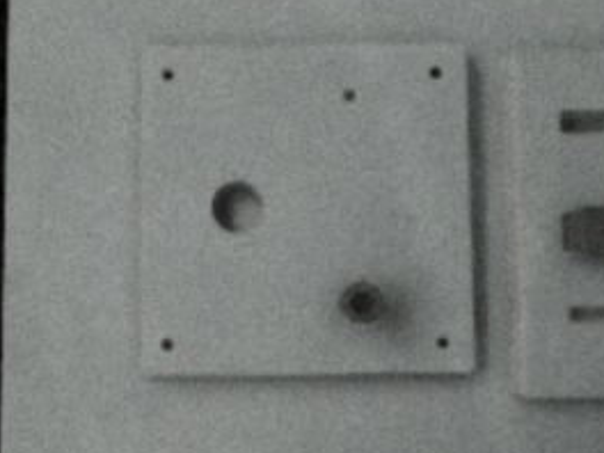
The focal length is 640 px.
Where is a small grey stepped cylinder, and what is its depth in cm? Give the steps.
Pixel: (353, 300)
Opposite edges: (338, 303), (382, 303)
Size in the image = 382 − 338 = 44 px
Physical size ≈ 1.3 cm
Depth = focal length × physical size / size in the image = 640 × 1.3 / 44 = 18.9 cm
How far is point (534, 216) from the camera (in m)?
0.213
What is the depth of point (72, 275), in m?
0.219
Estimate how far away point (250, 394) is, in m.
0.217
